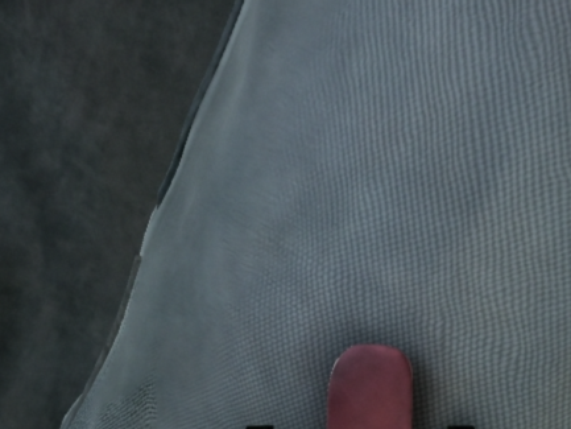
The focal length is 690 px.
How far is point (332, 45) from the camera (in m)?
0.170
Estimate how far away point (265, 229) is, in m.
0.185
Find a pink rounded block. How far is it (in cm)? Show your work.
Position in the image: (381, 425)
Edges: (327, 409), (412, 411)
Apparent size = √((412 − 327)² + (411 − 409)²) = 85 px
True size ≈ 2.1 cm
Distance from the camera = focal length × true size / apparent size = 690 × 2.1 / 85 = 17.0 cm
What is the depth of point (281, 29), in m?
0.183
